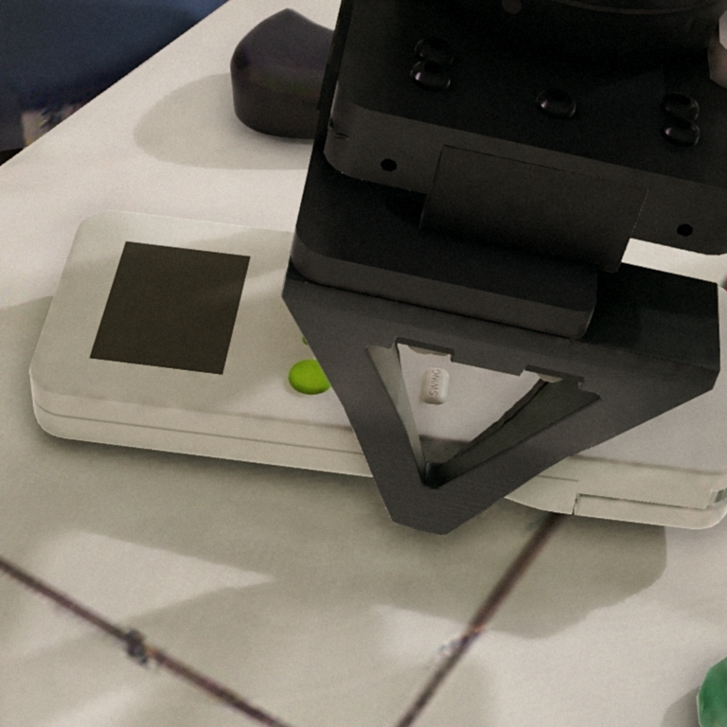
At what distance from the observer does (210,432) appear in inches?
13.56

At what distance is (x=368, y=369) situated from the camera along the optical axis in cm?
29.4

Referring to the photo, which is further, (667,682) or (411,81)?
(667,682)

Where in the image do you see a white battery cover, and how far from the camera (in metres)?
(618, 511), 0.347 metres

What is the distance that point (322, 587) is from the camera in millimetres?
336

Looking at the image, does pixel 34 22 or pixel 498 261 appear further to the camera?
pixel 34 22

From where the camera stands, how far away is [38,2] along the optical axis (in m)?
1.078

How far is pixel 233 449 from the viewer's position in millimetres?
347

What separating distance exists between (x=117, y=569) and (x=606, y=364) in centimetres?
10.7

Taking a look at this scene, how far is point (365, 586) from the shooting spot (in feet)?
1.109

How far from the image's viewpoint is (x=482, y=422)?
1.123 feet

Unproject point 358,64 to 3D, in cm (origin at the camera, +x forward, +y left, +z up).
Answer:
(26.7, 0.1, 4.4)

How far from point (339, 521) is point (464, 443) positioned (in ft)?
0.098

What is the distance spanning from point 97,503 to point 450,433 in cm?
6.8

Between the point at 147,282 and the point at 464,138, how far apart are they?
4.65 inches

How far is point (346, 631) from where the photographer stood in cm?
32.9

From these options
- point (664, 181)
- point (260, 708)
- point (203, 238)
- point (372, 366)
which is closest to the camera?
point (664, 181)

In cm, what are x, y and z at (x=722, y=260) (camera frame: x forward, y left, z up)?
(42.9, -8.5, 2.4)
